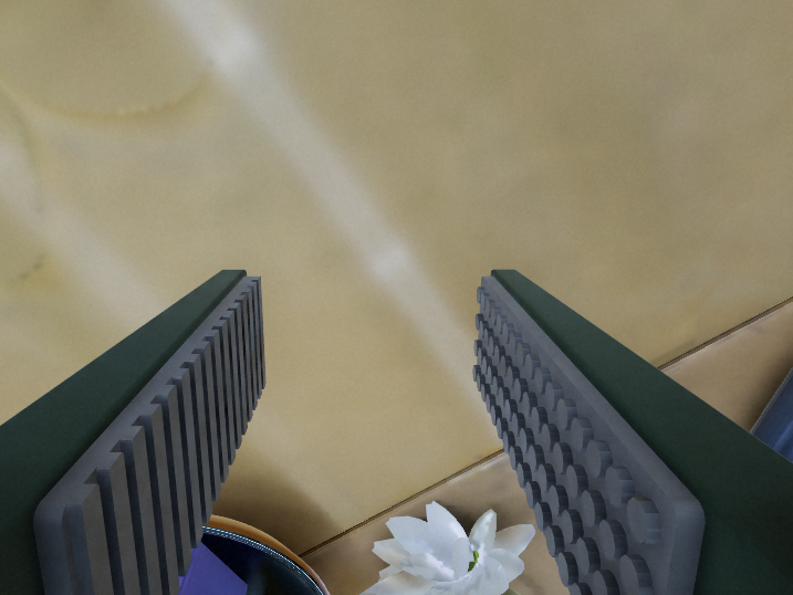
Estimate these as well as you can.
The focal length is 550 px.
Q: what in-plane offset gets the end effector aligned with the spot at 449,540 in the wrist cam view
A: Correction is 0.029 meters right and 0.103 meters down.
Q: what in-plane offset gets the end effector aligned with the spot at 400,574 in the wrist cam view
A: Correction is 0.011 meters right and 0.114 meters down.
Q: what in-plane offset gets the end effector aligned with the spot at 789,400 in the wrist cam view
A: Correction is 0.128 meters right and 0.042 meters down.
Q: how far forward along the gripper's axis is the spot at 400,574 relative to the finger tips
A: That'd be 0.064 meters.
Q: Moving forward 0.04 meters along where it's aimed, does the hand stay short of the spot at 789,400? Return a boolean.
A: true
